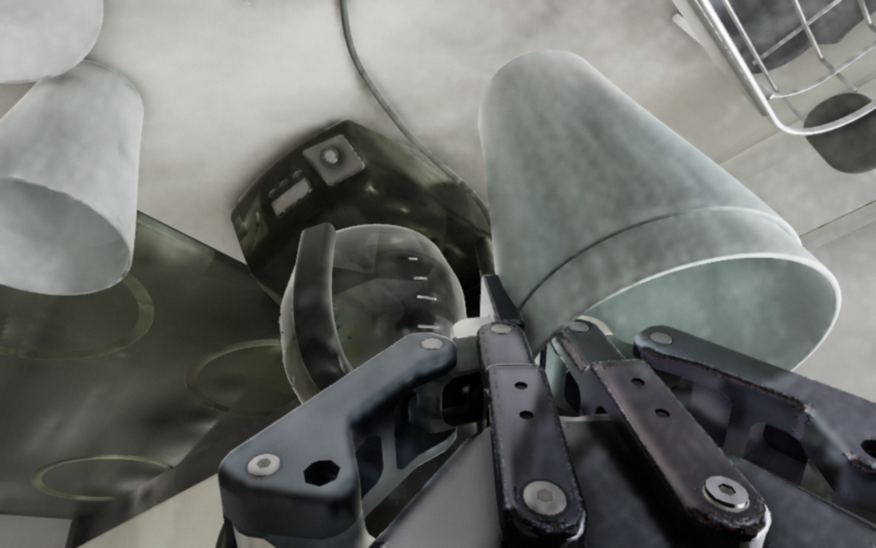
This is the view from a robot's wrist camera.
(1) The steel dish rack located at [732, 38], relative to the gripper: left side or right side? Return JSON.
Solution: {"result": "right"}
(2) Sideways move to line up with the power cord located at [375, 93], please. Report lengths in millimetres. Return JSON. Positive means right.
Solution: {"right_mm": -60}
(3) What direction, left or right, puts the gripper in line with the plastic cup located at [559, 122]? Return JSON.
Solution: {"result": "right"}
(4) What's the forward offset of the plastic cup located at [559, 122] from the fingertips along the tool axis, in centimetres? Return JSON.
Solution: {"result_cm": 1.9}
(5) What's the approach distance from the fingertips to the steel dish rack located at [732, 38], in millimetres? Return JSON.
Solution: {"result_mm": 230}
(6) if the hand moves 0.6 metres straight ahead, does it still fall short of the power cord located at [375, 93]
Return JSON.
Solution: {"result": false}
